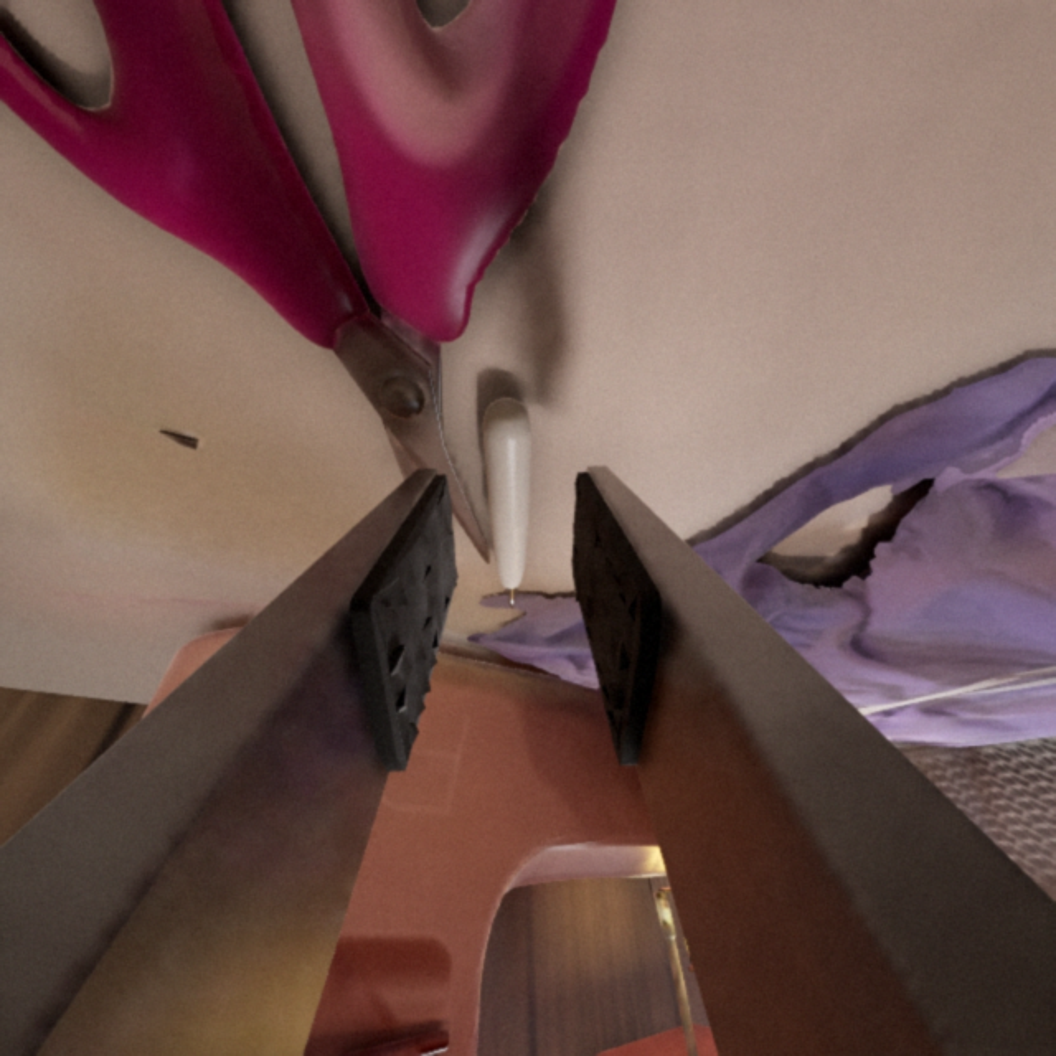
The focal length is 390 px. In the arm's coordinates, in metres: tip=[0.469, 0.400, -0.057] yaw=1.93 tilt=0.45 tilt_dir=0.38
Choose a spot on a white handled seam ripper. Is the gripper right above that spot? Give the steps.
White handled seam ripper: pixel (507, 515)
Spot straight below the gripper: (512, 474)
Offset right in the image ~ -0.002 m
Offset up in the image ~ -0.014 m
Image right, in the arm's axes = (cos(yaw), sin(yaw)) = (cos(1.93), sin(1.93)) = (-0.352, 0.936)
Image up, in the arm's axes = (-sin(yaw), cos(yaw)) = (-0.936, -0.352)
Move = offset right * image right + offset up * image up = -0.002 * (-0.352, 0.936) + (-0.014) * (-0.936, -0.352) = (0.014, 0.003) m
Target = tip + move = (0.469, 0.400) + (0.014, 0.003) = (0.483, 0.403) m
Distance to move = sqrt(0.014**2 + 0.003**2) = 0.014 m
Lined up (within 0.02 m)? 0.014 < 0.02, so yes
